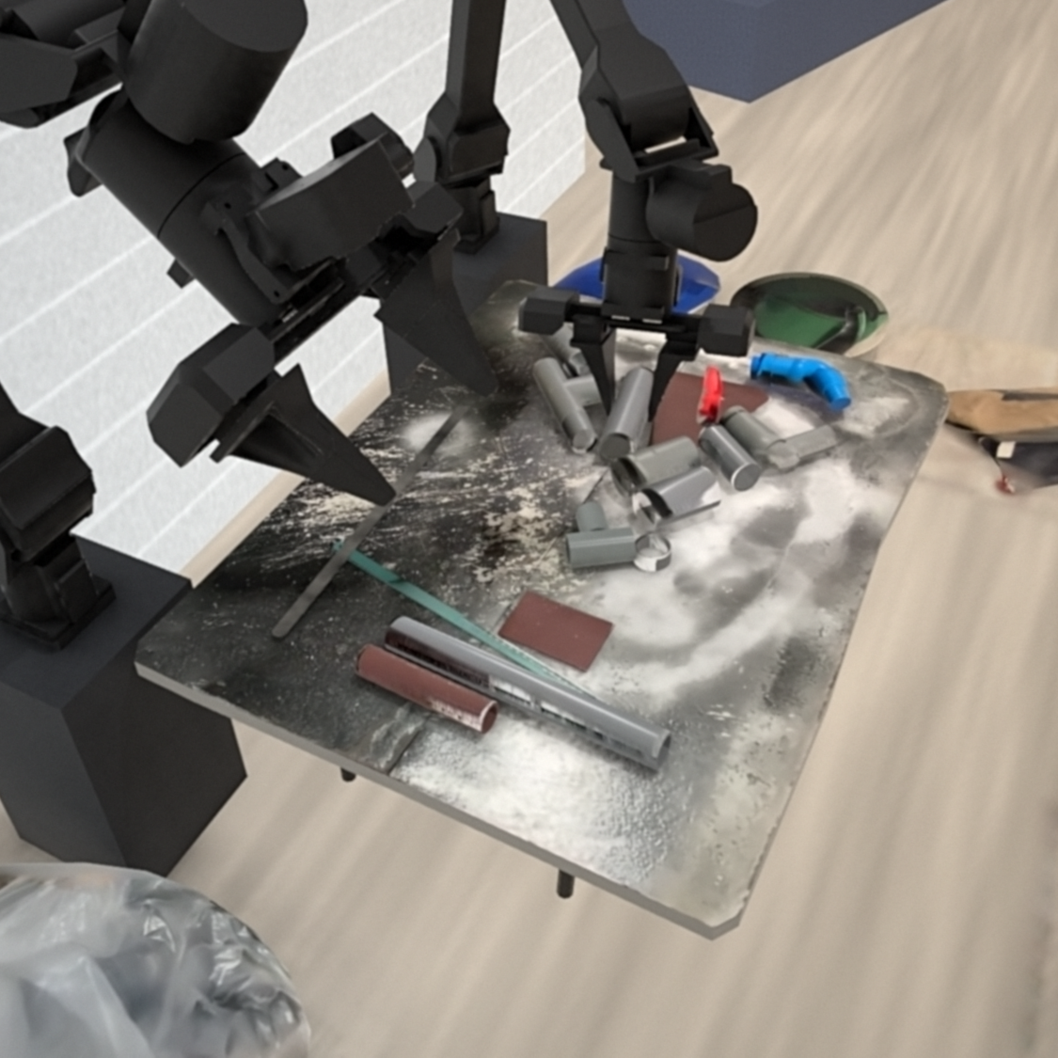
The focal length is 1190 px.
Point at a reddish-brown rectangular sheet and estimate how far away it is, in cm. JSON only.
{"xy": [581, 635], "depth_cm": 82.4}
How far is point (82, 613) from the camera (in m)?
0.85
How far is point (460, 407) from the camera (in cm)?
104.3
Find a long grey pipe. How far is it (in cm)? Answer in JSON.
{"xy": [635, 740], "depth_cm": 72.8}
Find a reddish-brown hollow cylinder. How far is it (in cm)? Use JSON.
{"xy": [378, 665], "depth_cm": 79.1}
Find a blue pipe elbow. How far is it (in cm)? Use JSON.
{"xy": [819, 382], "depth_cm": 99.6}
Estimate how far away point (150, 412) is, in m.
0.50
